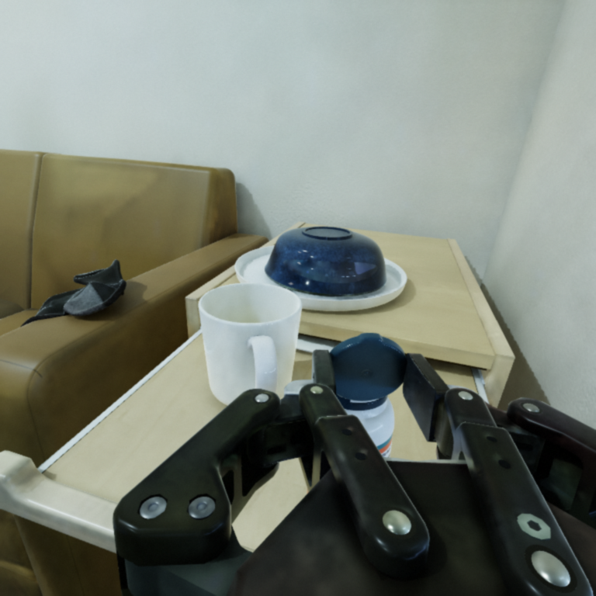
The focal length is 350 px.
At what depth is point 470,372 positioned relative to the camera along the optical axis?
0.408 m

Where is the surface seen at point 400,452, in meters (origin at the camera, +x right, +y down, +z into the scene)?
(0.086, 0.129, 0.293)

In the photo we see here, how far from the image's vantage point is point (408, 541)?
0.061 m

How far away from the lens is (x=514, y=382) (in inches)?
23.53

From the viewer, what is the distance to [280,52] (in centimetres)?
83.3

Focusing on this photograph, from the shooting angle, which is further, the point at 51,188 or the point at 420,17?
the point at 51,188

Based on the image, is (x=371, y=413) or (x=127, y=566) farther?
(x=371, y=413)

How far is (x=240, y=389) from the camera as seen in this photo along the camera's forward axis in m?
0.305

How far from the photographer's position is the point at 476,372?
1.342 ft

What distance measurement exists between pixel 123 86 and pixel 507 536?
1215 mm

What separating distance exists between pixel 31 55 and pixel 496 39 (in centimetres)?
121.3

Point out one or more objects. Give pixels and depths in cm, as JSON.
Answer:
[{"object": "dark blue bowl", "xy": [327, 257], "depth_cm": 46.8}]

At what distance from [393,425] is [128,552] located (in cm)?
15.5

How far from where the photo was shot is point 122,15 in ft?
2.953

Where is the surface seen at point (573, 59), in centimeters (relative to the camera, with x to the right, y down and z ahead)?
(45.9, -39.7, 58.6)

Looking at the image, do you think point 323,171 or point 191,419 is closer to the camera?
point 191,419

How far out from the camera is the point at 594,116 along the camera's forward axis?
1.604 ft

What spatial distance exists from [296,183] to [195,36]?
0.429 meters
